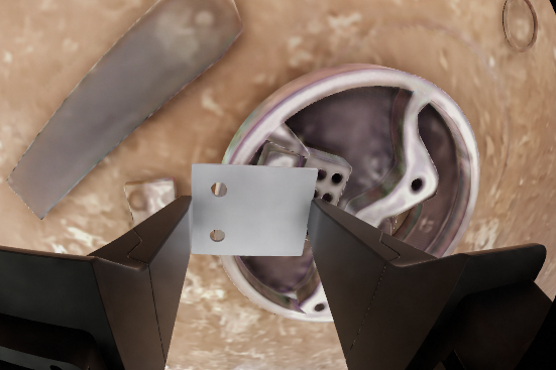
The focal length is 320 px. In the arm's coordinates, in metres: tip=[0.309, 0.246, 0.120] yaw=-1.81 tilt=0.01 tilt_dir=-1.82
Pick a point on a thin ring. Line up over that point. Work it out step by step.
Thin ring: at (535, 37)
Spot straight below the gripper: (242, 172)
Offset right in the picture ≈ 0.182 m
Offset up in the picture ≈ 0.094 m
Picture right, in the arm's axes = (cos(yaw), sin(yaw)) = (cos(-1.81), sin(-1.81)) = (-0.237, -0.972)
Picture up, in the arm's axes = (-sin(yaw), cos(yaw)) = (0.972, -0.237)
Move = offset right · picture right + offset up · picture up = 0.182 · (-0.237, -0.972) + 0.094 · (0.972, -0.237) = (0.048, -0.199) m
New position = tip + move = (0.309, 0.246) + (0.048, -0.199) = (0.357, 0.047) m
Distance to move = √(0.048² + (-0.199)²) = 0.205 m
Lined up to begin with (within 0.02 m)? 0.205 ≥ 0.02, so no
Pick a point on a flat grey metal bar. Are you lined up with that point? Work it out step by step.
Flat grey metal bar: at (64, 157)
Spot straight below the gripper: (242, 172)
Offset right in the picture ≈ -0.090 m
Offset up in the picture ≈ 0.003 m
Picture right, in the arm's axes = (cos(yaw), sin(yaw)) = (cos(-1.81), sin(-1.81)) = (-0.237, -0.972)
Picture up, in the arm's axes = (-sin(yaw), cos(yaw)) = (0.972, -0.237)
Move = offset right · picture right + offset up · picture up = -0.090 · (-0.237, -0.972) + 0.003 · (0.972, -0.237) = (0.024, 0.087) m
New position = tip + move = (0.309, 0.246) + (0.024, 0.087) = (0.333, 0.333) m
Distance to move = √(0.024² + 0.087²) = 0.090 m
Lined up (within 0.02 m)? 0.090 ≥ 0.02, so no
